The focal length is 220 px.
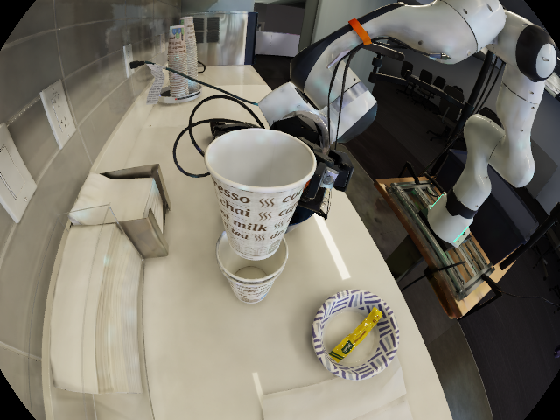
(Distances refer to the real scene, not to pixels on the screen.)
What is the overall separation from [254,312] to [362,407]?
9.46 inches

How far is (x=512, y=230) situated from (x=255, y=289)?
3.048ft

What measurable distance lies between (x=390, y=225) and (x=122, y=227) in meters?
1.838

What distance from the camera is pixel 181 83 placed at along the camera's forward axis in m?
0.782

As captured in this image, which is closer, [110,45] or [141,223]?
[141,223]

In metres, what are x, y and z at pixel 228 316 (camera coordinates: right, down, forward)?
(-0.081, 0.169, 0.319)

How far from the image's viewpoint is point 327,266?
40.4 centimetres

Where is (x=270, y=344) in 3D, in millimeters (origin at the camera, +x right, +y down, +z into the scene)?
(-14, 206, 297)

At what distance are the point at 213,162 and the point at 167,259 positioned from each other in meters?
0.275

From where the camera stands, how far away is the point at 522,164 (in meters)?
0.296

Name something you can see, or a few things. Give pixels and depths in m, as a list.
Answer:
- napkin holder (148, 242): 0.330 m
- cup (253, 292): 0.279 m
- yellow packet (365, 325): 0.299 m

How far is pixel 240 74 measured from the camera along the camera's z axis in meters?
1.241

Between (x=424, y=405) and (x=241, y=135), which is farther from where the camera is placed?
(x=424, y=405)

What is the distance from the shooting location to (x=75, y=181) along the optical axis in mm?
295

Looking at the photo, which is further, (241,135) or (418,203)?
(418,203)

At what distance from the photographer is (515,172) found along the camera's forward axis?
32.0cm

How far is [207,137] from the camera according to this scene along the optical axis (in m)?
0.657

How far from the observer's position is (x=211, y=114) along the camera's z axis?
78.0 centimetres
